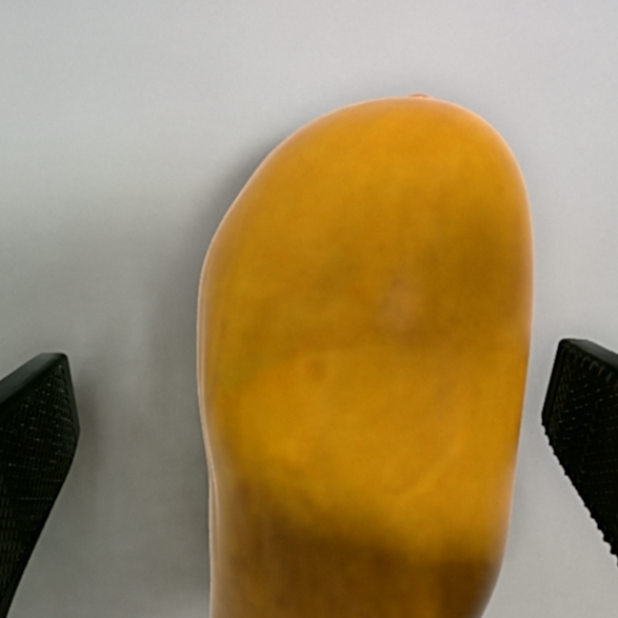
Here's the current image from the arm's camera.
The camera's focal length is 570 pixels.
range to the yellow mango located at 402,476: 84 millimeters
camera depth of the spot at 35,559: 151 millimeters
the spot at 175,254 distance from lens: 133 millimeters
distance between the yellow mango located at 402,476 and the spot at 257,71: 90 millimeters
the spot at 223,515 to the spot at 252,146 dist: 77 millimeters
viewer distance to the spot at 252,146: 128 millimeters
the spot at 294,283 distance from viewpoint: 82 millimeters
